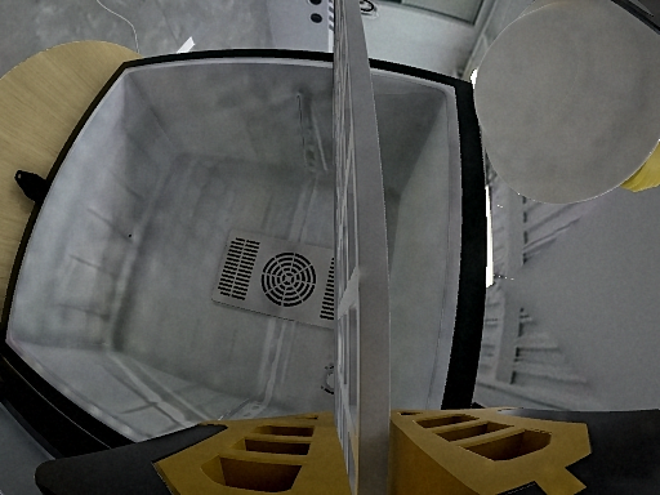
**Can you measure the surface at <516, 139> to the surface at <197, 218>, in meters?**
0.432

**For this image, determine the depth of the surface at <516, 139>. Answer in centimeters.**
11.2

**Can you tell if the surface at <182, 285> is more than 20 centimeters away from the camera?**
yes

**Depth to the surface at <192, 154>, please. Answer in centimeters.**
44.4

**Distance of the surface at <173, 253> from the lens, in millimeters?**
404

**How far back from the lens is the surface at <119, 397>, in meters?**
0.191

